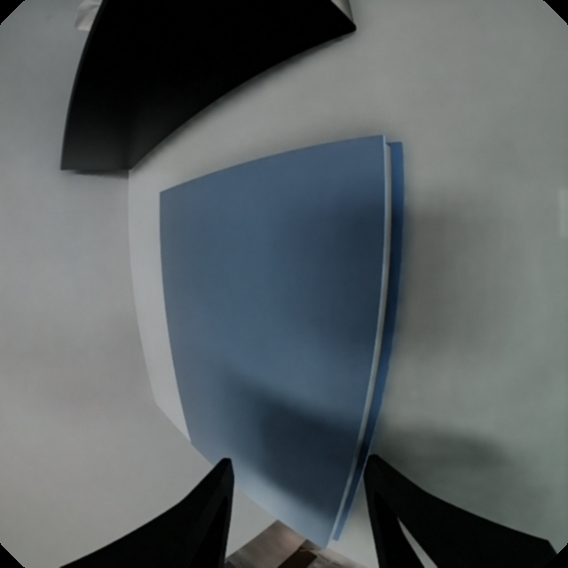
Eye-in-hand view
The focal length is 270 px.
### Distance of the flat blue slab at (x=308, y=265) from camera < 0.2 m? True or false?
true

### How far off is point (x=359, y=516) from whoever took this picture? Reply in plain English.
The z-distance from the camera to point (x=359, y=516) is 0.097 m.

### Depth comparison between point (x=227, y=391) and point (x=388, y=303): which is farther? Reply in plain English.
Of point (x=227, y=391) and point (x=388, y=303), the one sitting further away is point (x=227, y=391).

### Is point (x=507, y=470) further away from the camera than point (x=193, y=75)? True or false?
false

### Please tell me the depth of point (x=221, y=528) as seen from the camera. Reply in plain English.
Point (x=221, y=528) lies at roughly 0.061 m from the camera.

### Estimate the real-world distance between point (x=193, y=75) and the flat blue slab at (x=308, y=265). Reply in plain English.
The vector from point (x=193, y=75) to the flat blue slab at (x=308, y=265) has a length of 0.104 m.

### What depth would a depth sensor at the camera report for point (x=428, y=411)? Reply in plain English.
Along the camera's viewing axis, point (x=428, y=411) is 0.073 m out.

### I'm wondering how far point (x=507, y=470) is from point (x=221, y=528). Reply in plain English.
The straight-line distance between point (x=221, y=528) and point (x=507, y=470) is 0.100 m.

